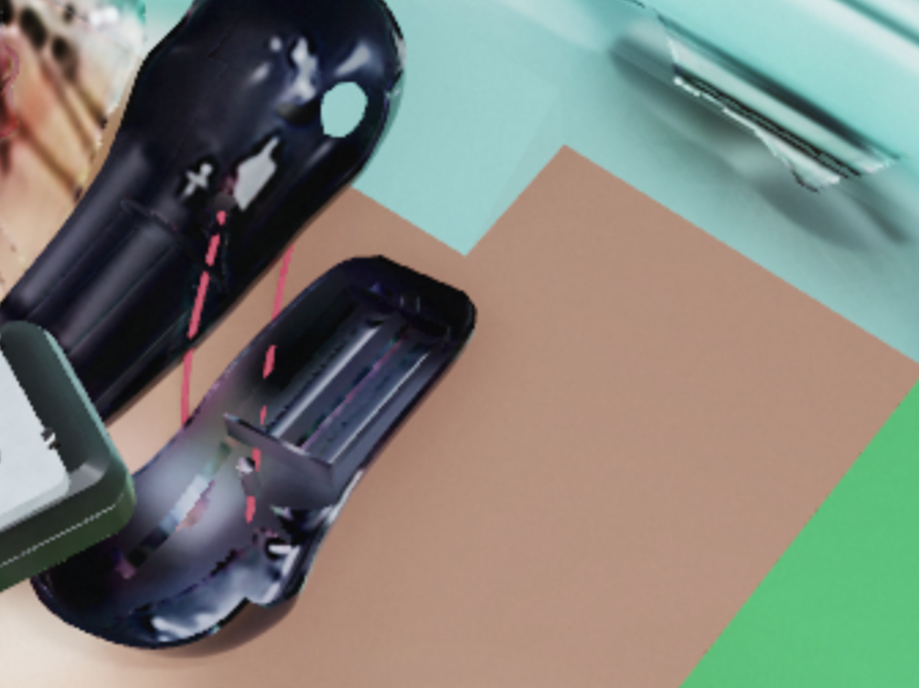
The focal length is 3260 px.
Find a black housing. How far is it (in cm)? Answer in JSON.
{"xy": [207, 555], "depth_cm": 86.6}
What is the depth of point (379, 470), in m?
0.87
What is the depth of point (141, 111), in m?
0.90
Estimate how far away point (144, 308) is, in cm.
89.3
